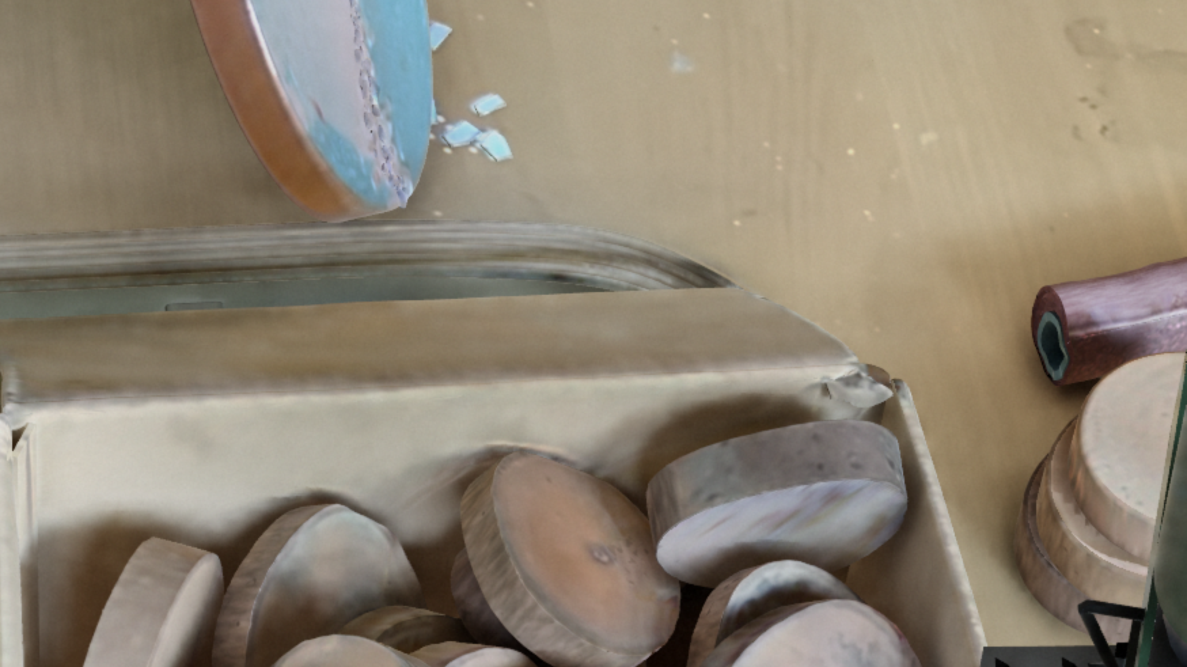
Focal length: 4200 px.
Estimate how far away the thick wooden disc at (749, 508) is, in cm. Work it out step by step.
Physical span: about 7.1 cm
Endpoints: (650, 524), (904, 483)
Apparent span = sqrt((904 - 650)^2 + (524 - 483)^2) = 257 px
Distance from the camera = focal length * physical span / apparent span = 4200 * 7.1 / 257 = 116.0 cm
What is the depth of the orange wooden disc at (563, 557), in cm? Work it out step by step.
Physical span: about 6.9 cm
Endpoints: (491, 467), (645, 659)
Apparent span = sqrt((645 - 491)^2 + (659 - 467)^2) = 246 px
Distance from the camera = focal length * physical span / apparent span = 4200 * 6.9 / 246 = 117.8 cm
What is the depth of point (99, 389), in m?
1.166
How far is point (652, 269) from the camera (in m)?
1.327
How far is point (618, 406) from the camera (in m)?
1.180
